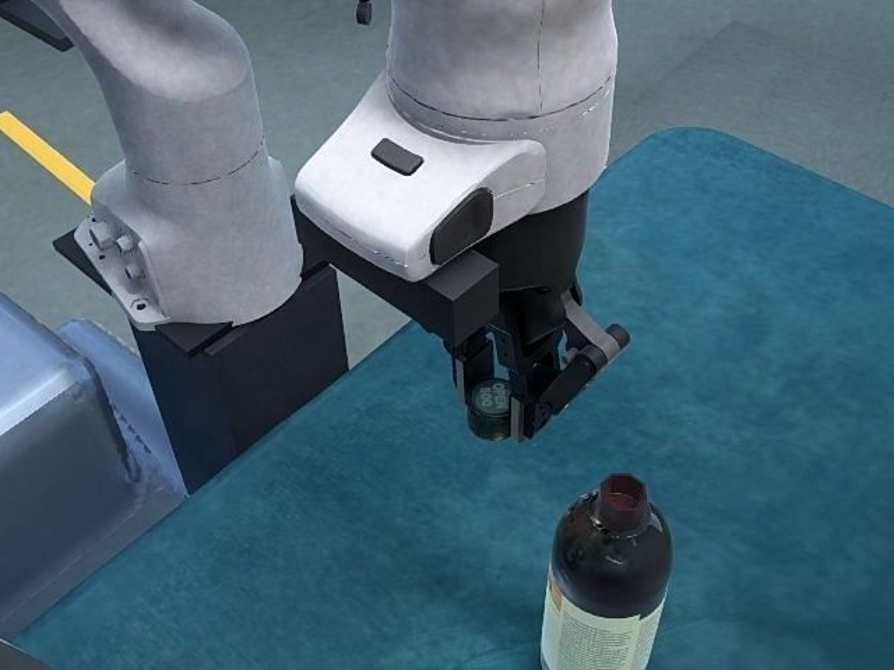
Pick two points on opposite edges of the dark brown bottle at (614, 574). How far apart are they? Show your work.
Actual span ≈ 6.5 cm
Endpoints: (549, 567), (668, 580)
Span in the image = √((668 - 549)² + (580 - 567)²) = 120 px
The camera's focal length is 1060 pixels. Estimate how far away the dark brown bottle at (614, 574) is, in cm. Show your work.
Depth = focal length · actual span / span in the image = 1060 · 6.5 / 120 = 57.4 cm
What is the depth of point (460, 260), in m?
0.394
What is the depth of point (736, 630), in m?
0.687
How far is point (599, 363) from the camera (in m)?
0.458
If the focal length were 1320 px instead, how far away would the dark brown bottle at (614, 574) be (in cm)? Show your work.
Depth = focal length · actual span / span in the image = 1320 · 6.5 / 120 = 71.5 cm
